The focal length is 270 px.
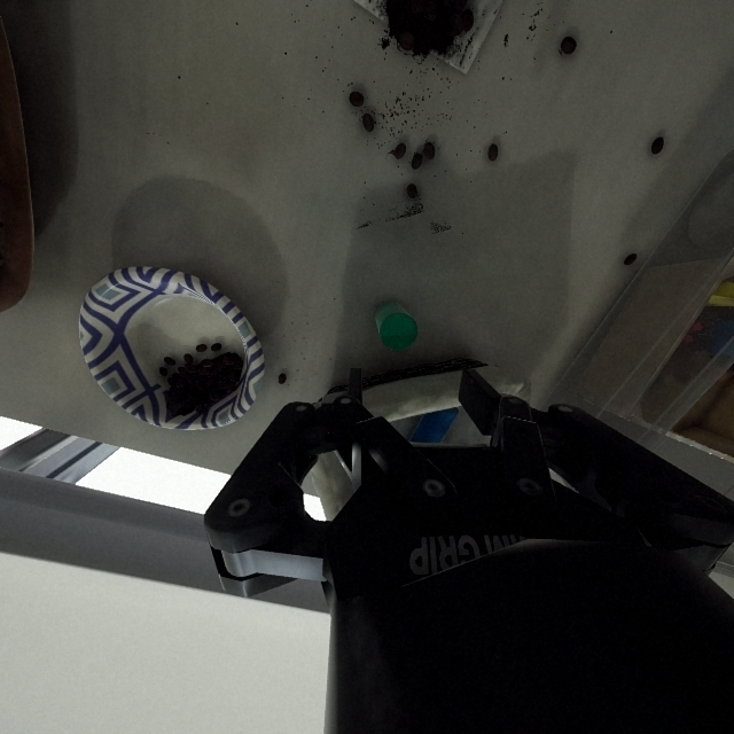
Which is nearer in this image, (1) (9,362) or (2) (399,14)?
(2) (399,14)

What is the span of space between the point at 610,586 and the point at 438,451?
62 millimetres

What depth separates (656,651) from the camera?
0.027 m

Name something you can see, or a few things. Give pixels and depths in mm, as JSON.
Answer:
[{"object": "green cylinder", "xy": [400, 322], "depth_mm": 201}, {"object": "patterned bowl", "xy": [130, 359], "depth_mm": 252}, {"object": "serviette", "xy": [470, 46], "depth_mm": 189}]

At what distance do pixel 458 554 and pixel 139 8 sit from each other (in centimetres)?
34.9

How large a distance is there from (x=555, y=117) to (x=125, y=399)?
427mm

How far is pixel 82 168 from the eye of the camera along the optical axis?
0.691 ft

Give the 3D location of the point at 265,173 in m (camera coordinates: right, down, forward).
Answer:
(-0.081, -0.154, 0.215)

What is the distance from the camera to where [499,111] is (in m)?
0.204

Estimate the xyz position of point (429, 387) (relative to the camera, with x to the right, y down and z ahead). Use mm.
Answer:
(49, 16, 211)

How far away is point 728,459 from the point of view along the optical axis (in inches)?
8.67

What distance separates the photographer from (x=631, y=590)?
0.106ft

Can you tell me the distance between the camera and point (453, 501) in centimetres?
6.6

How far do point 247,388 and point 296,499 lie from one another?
196 mm

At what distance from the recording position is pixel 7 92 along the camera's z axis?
160mm

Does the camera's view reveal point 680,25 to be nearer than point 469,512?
No

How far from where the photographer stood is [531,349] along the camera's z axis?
0.906 ft
